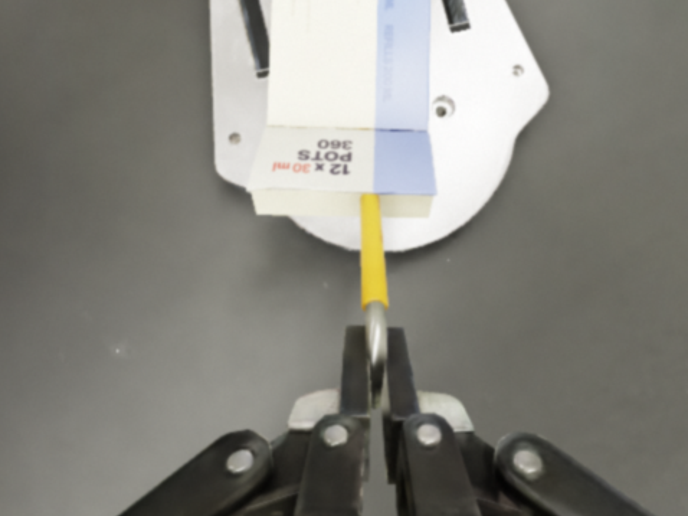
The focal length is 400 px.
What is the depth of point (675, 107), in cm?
24.6
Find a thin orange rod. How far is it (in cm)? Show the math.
Position in the image: (370, 255)
Opposite edges: (372, 194), (377, 409)
Span in the image = sqrt((377 - 372)^2 + (409 - 194)^2) = 215 px
Real span ≈ 7.2 cm
Depth = focal length * real span / span in the image = 400 * 7.2 / 215 = 13.4 cm
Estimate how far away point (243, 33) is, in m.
0.23
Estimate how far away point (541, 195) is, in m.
0.24
